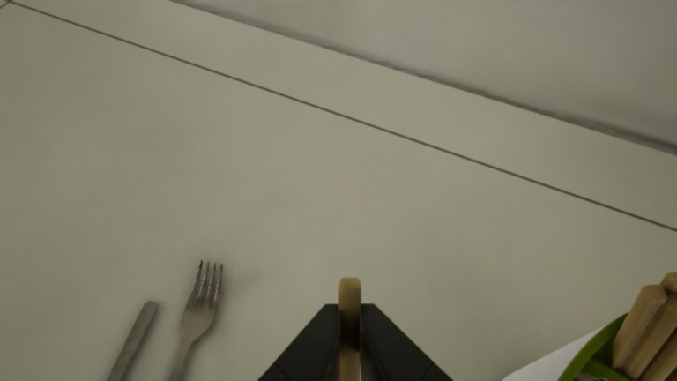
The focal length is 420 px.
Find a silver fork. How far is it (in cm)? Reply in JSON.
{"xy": [195, 324], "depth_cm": 31.8}
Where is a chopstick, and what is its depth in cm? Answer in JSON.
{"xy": [653, 338], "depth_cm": 14.6}
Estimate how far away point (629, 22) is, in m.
0.345
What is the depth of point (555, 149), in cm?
41.3
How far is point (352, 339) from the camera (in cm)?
11.1
